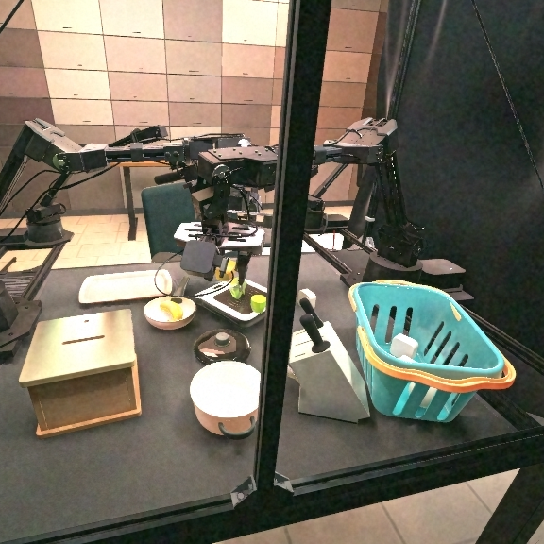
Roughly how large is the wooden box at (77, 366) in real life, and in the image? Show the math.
Real size ≈ 17.8 cm
Edges: (70, 317), (86, 428)
Size in pixels = √((86 - 70)² + (428 - 317)²) = 112 px
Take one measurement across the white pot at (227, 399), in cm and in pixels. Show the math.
Real size ≈ 12.0 cm
Edges: (221, 435), (227, 358)
Size in pixels = √((227 - 221)² + (435 - 358)²) = 77 px
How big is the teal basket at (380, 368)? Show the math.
Real size ≈ 24.7 cm
Edges: (424, 285), (446, 422)
Size in pixels = √((446 - 424)² + (422 - 285)²) = 139 px
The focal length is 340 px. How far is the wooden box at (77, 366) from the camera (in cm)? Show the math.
Distance from the camera = focal length · real size / size in pixels = 340 · 17.8 / 112 = 54.0 cm
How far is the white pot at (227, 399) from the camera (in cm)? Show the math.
Distance from the camera = focal length · real size / size in pixels = 340 · 12.0 / 77 = 53.0 cm
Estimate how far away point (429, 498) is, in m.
1.179
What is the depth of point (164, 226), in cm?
139.3
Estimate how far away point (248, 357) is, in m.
0.667
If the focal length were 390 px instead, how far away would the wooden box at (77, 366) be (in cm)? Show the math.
Distance from the camera = focal length · real size / size in pixels = 390 · 17.8 / 112 = 62.0 cm
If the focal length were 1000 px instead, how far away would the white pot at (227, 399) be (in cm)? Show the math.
Distance from the camera = focal length · real size / size in pixels = 1000 · 12.0 / 77 = 155.8 cm
